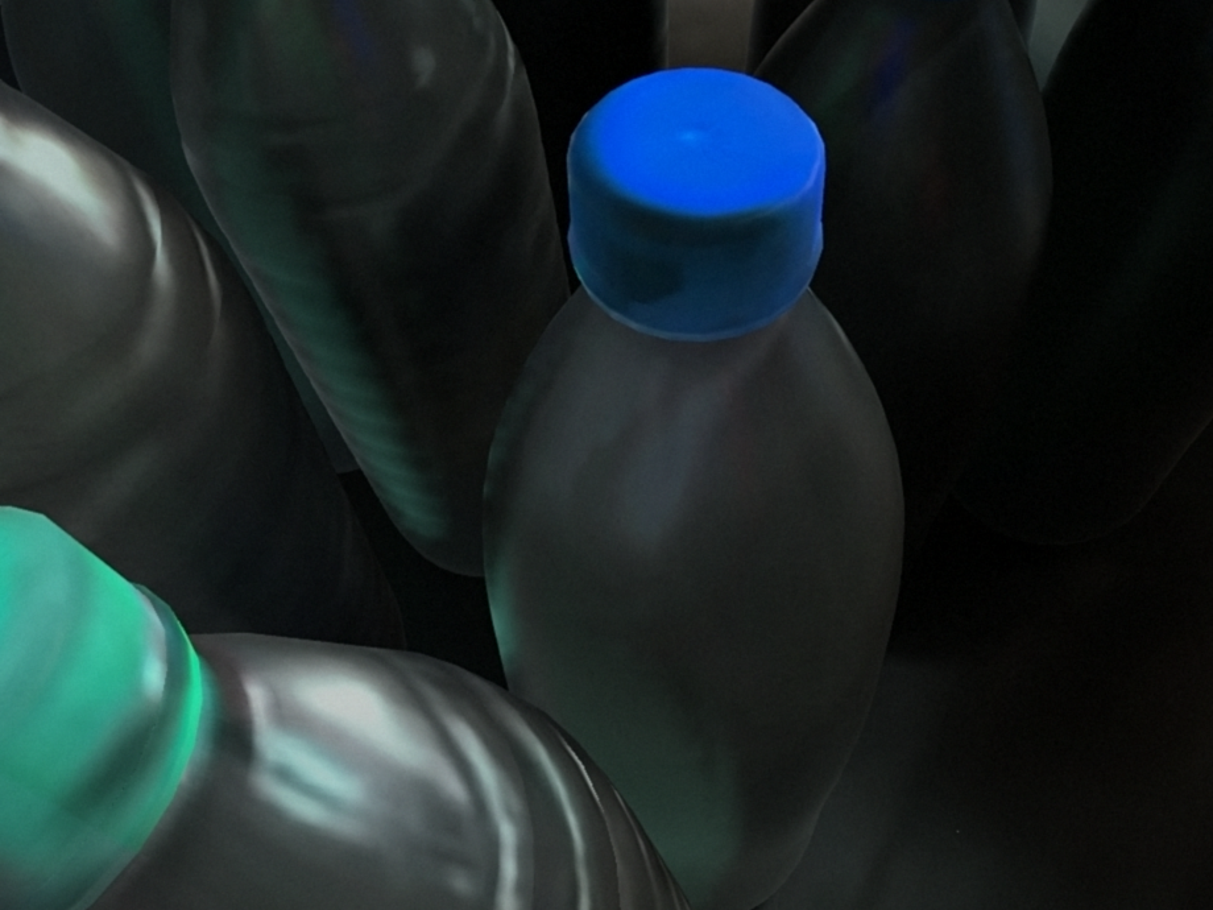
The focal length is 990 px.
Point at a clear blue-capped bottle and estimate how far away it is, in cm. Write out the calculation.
Location: (713, 694)
Opposite edges: (482, 496), (903, 496)
Size in pixels = 903 - 482 = 421 px
Real size ≈ 6.5 cm
Depth = focal length × real size / size in pixels = 990 × 6.5 / 421 = 15.3 cm
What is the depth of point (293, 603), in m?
0.23
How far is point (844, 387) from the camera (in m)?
0.14
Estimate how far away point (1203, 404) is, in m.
0.28
